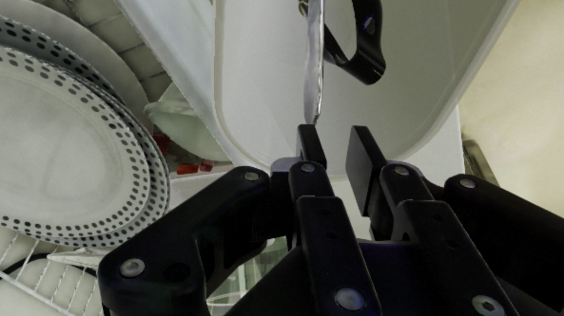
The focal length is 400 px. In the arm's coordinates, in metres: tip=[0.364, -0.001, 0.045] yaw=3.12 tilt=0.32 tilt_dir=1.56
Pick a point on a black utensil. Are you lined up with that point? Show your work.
Black utensil: pixel (362, 65)
Going straight down, the gripper lands at: (320, 71)
Error right in the image ≈ 0.020 m
Error up in the image ≈ 0.008 m
Image right, in the arm's axes = (cos(yaw), sin(yaw)) = (cos(3.12), sin(3.12)) = (-1.000, 0.022)
Image up, in the arm's axes = (-sin(yaw), cos(yaw)) = (-0.022, -1.000)
Move = error right × image right + error up × image up = 0.020 × (-1.000, 0.022) + 0.008 × (-0.022, -1.000) = (-0.020, -0.008) m
Target = tip + move = (0.364, -0.001) + (-0.020, -0.008) = (0.344, -0.009) m
Distance to move = √((-0.020)² + (-0.008)²) = 0.022 m
Lined up (within 0.02 m)? 0.022 ≥ 0.02, so no
